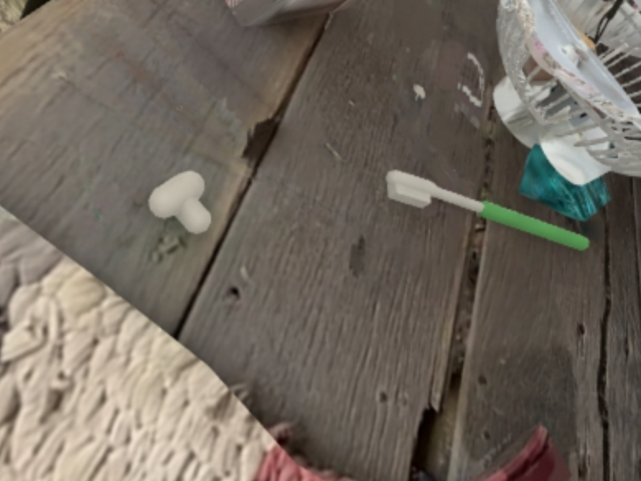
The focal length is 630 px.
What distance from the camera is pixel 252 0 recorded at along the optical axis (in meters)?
0.317

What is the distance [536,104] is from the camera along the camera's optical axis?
1.374 ft

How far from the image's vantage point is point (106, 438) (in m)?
0.211

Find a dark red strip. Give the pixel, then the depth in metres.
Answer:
(529, 458), 0.331 metres

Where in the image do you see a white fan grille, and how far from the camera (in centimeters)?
(538,50), 28.3 centimeters

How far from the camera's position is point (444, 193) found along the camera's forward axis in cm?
37.0

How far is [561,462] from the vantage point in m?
0.345

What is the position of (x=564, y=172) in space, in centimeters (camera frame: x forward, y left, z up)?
(39.7, -15.3, 4.5)

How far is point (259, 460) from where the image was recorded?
0.785 ft

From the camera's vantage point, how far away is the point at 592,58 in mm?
315

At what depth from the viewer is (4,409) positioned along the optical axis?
19.6 cm

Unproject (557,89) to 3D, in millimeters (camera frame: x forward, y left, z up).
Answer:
(409, -156, 101)
